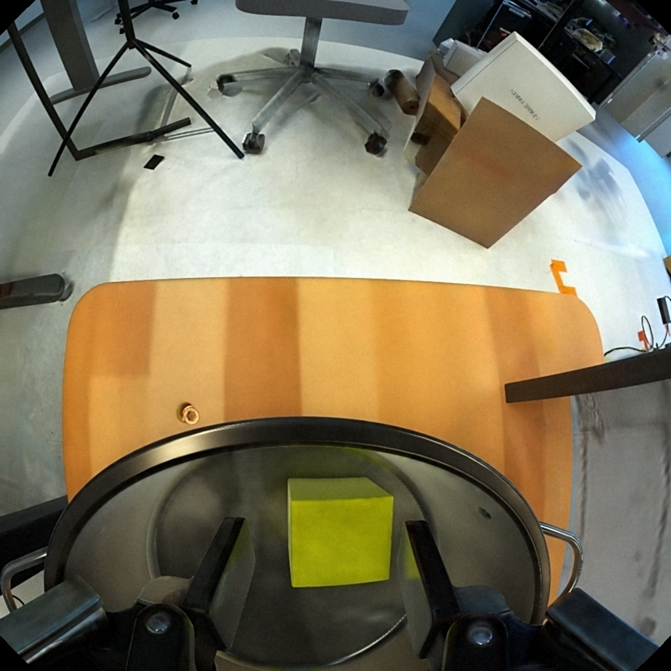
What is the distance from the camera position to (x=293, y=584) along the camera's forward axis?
68 millimetres

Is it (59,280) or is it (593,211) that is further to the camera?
(593,211)

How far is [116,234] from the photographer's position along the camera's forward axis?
68.0cm

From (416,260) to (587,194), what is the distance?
1.329m

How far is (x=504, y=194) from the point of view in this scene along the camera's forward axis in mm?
663

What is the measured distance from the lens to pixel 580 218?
107.8 centimetres

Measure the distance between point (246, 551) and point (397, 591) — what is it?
2.90 inches

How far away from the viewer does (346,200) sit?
0.825 metres

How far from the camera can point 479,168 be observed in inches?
24.41

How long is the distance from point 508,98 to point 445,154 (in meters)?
0.297

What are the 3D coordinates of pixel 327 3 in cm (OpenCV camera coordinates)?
(-1.9, -78.0, 42.6)

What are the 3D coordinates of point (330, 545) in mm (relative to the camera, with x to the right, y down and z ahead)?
(-1, 58, 73)

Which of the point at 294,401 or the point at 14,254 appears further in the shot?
the point at 14,254

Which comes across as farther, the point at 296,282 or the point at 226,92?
the point at 226,92

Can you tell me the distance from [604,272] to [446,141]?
3.344 feet

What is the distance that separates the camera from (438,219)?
84.4 cm

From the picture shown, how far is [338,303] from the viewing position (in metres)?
0.125
